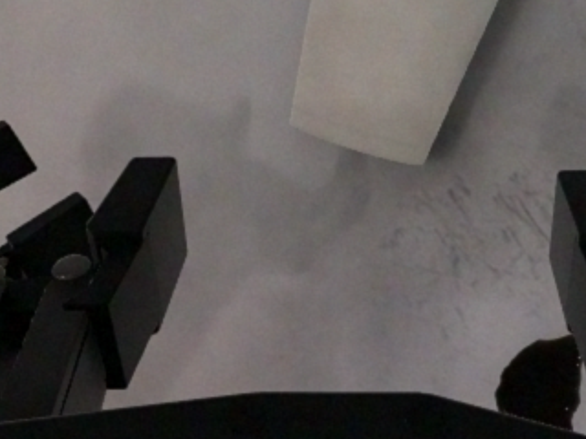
- Relative to the camera, is pixel [358, 187] farther off than the black stain at [515, 377]? Return a boolean.
- True
- Work out which of the paper cup at [394, 28] and pixel [160, 53] is closer to the camera. Tell me briefly.
- Pretty sure it's the paper cup at [394, 28].
- is pixel [207, 253] further away than 15 cm from cam
Return a boolean.
- True
